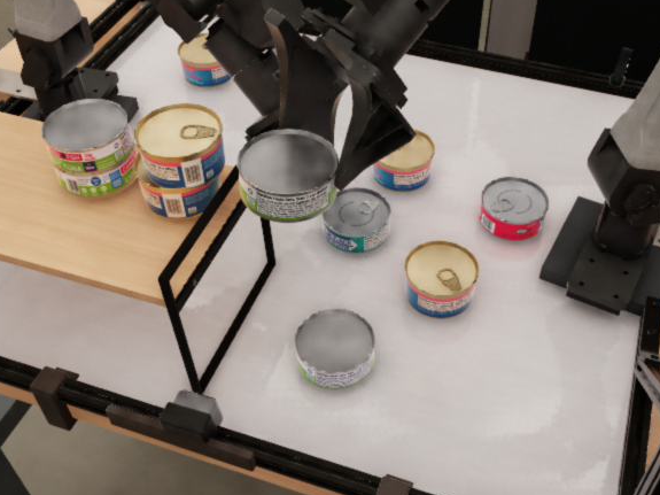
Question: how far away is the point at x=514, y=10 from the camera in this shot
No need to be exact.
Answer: The depth of the point at x=514, y=10 is 83 inches.

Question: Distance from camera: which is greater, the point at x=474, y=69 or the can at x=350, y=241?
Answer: For the point at x=474, y=69 versus the can at x=350, y=241, the deeper object is the point at x=474, y=69.

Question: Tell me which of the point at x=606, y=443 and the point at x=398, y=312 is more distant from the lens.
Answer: Comparing the point at x=606, y=443 with the point at x=398, y=312, the object at greater depth is the point at x=398, y=312.

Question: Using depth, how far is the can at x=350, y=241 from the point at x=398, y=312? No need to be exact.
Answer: The direct distance between the can at x=350, y=241 and the point at x=398, y=312 works out to 4 inches.

